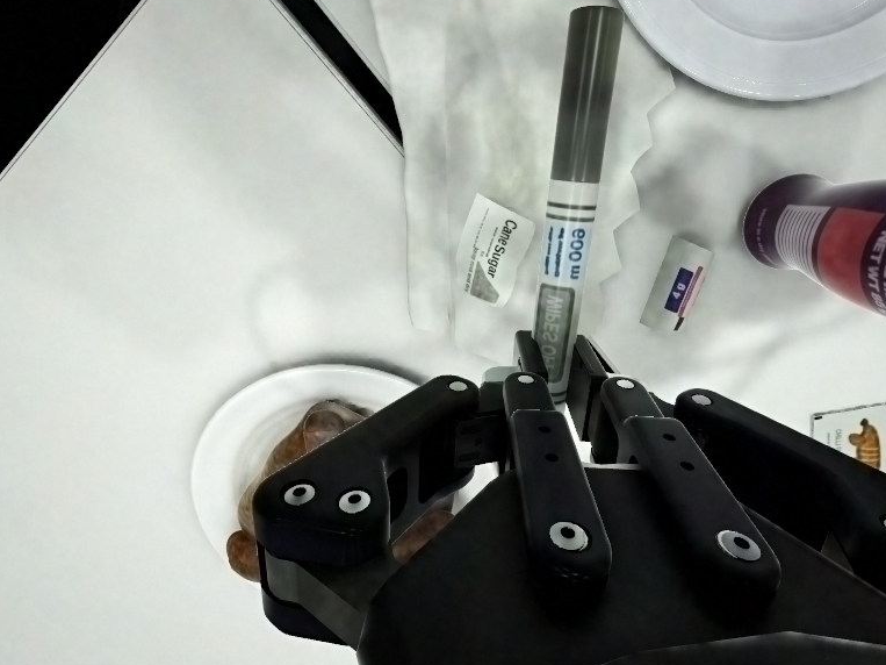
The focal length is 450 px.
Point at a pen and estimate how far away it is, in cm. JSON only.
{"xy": [563, 309], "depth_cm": 14.7}
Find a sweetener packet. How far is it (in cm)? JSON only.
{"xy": [495, 258], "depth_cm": 23.2}
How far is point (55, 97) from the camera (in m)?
0.440
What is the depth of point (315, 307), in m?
0.249
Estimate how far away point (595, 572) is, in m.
0.062
